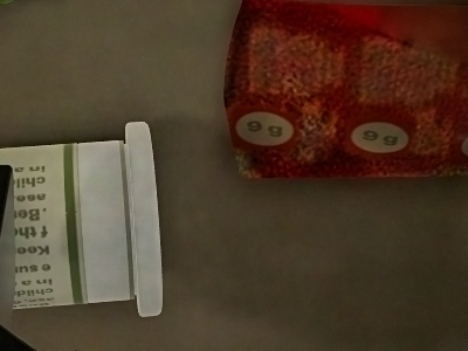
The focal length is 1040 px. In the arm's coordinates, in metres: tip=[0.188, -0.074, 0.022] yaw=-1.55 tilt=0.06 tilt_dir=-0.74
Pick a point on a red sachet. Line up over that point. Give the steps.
Red sachet: at (382, 66)
Where the gripper would land: (231, 104)
Offset right in the image ≈ 0.029 m
Offset up in the image ≈ 0.008 m
Image right, in the arm's axes = (cos(yaw), sin(yaw)) = (cos(-1.55), sin(-1.55)) = (0.021, -1.000)
Image up, in the arm's axes = (-sin(yaw), cos(yaw)) = (1.000, 0.021)
Move = offset right × image right + offset up × image up = 0.029 × (0.021, -1.000) + 0.008 × (1.000, 0.021) = (0.009, -0.029) m
Goal = tip + move = (0.188, -0.074) + (0.009, -0.029) = (0.197, -0.103) m
Length of the move = √(0.009² + (-0.029)²) = 0.030 m
Lined up already (within 0.02 m)? 0.030 ≥ 0.02, so no
